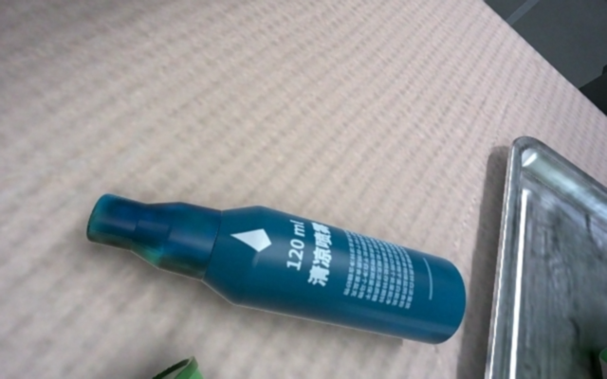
In camera coordinates, the point at x=398, y=261 has a depth of 15 cm.
A straight line from the blue bottle @ x=364, y=282 to the point at x=266, y=281 would be 4 cm long.
Judging by eye, the point at x=179, y=237 is 13 cm from the camera.
The distance between the lens and the blue bottle @ x=364, y=282 is 14 cm.
